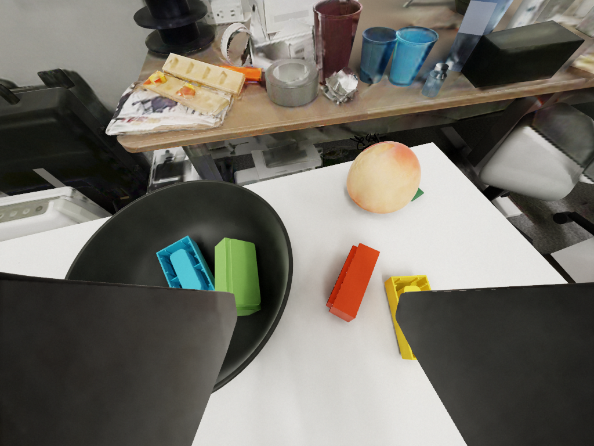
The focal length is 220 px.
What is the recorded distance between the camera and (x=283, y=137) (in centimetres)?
126.8

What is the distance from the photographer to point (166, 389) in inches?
1.56

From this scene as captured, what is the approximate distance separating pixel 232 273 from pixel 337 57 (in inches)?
19.68

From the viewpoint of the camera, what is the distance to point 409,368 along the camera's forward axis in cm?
18.1

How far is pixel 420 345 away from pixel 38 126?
1.153 m

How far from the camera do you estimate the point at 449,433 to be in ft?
0.528

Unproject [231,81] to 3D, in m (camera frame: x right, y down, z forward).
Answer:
(-0.147, -0.317, 0.491)

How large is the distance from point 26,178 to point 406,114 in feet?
5.929

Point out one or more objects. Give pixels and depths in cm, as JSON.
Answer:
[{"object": "duct tape roll", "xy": [285, 85], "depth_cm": 44.9}, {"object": "peach", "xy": [390, 190], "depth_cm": 20.5}, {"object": "crumpled ball", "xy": [341, 86], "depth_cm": 45.4}, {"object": "green building block", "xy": [234, 264], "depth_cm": 18.4}, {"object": "red building block", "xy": [361, 274], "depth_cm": 18.9}]

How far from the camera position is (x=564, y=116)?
69.4 cm

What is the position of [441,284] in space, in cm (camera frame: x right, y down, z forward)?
(14.1, 6.0, 21.4)

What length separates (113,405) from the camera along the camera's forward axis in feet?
0.094

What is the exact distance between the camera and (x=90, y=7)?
0.706 meters

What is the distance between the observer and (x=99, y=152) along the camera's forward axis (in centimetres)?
84.3

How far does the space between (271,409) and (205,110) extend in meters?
0.487

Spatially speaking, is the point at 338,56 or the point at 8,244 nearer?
the point at 8,244

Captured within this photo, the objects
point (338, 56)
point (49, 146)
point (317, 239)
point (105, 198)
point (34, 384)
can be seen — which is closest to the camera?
point (34, 384)
